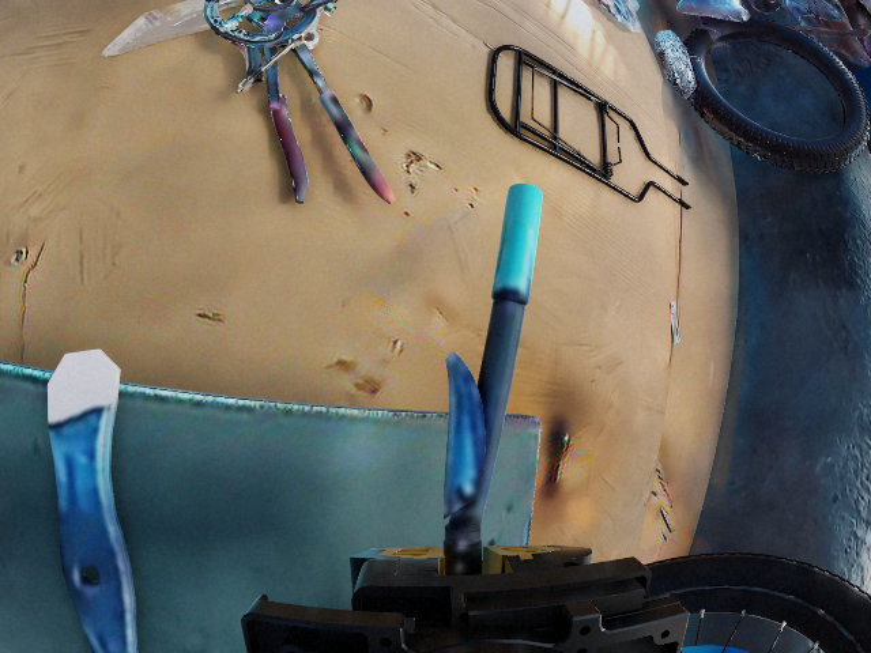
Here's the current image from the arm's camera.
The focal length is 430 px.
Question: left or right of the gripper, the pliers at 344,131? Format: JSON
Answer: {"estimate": "left"}

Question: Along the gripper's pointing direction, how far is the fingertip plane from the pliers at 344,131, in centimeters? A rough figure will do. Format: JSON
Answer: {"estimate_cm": 11}

